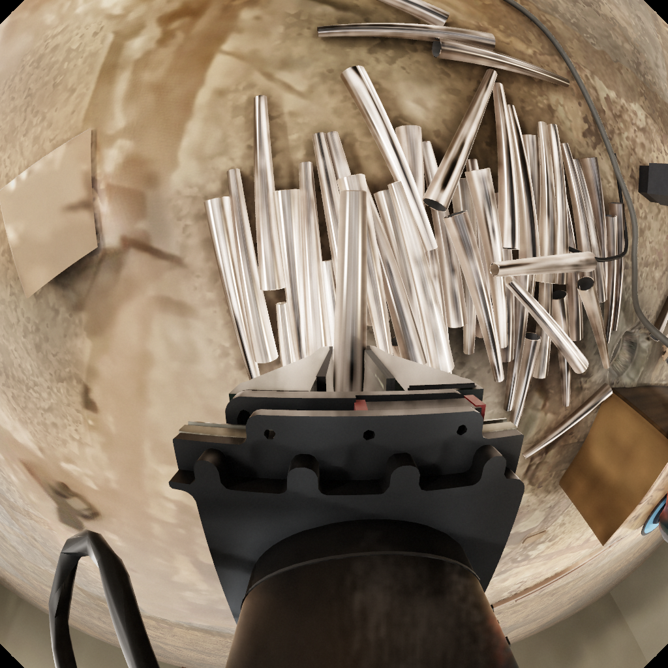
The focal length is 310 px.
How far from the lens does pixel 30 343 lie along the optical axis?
247 mm

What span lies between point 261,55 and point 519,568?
1011 mm

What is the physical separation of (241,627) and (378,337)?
0.22 m

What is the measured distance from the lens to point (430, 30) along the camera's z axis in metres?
0.17

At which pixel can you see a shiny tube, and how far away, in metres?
[353,320], 0.128 metres

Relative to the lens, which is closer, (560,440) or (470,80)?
(470,80)

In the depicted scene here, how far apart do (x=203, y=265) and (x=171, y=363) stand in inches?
3.94

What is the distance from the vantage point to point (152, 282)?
24.2cm

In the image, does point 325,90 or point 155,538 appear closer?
point 325,90

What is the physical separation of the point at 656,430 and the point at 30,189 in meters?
0.77

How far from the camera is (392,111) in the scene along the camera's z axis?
209 millimetres

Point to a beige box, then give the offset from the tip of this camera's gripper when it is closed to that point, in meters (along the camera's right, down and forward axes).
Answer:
[46,245], offset (-0.283, -0.104, 0.046)

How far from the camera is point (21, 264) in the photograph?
19.6 cm

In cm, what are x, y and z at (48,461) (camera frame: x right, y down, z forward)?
(-44.1, 19.7, 31.3)

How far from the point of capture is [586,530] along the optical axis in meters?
0.51

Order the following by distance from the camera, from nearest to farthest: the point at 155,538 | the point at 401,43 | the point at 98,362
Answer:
the point at 401,43
the point at 98,362
the point at 155,538

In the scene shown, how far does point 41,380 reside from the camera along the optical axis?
26.4cm

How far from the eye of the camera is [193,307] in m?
0.25

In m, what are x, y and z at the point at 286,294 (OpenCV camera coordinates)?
(-0.038, -0.031, 0.245)

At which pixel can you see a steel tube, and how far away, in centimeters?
[551, 435], 33.1 centimeters
